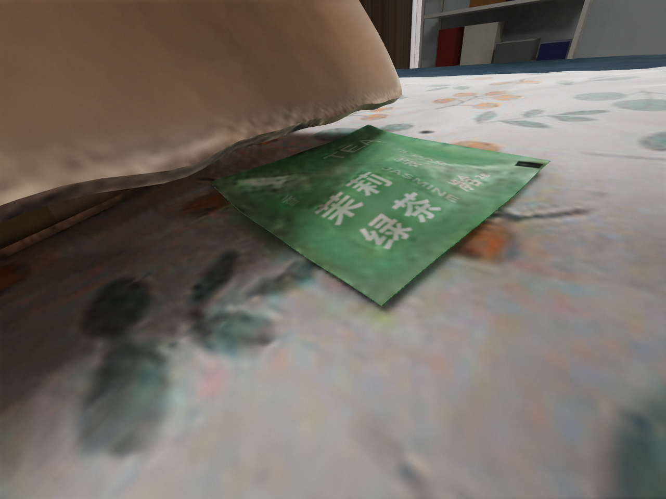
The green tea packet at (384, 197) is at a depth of 3.6 inches.
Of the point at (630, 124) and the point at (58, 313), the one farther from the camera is the point at (630, 124).
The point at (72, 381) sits 2.2 inches from the camera.
